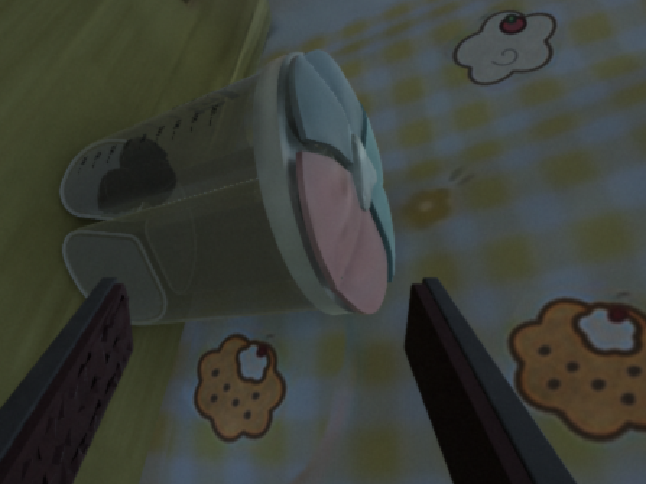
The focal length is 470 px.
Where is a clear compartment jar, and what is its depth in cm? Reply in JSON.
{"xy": [204, 210], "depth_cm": 20.6}
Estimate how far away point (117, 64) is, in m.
0.32
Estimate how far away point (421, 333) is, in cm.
10.2
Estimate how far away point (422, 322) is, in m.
0.10
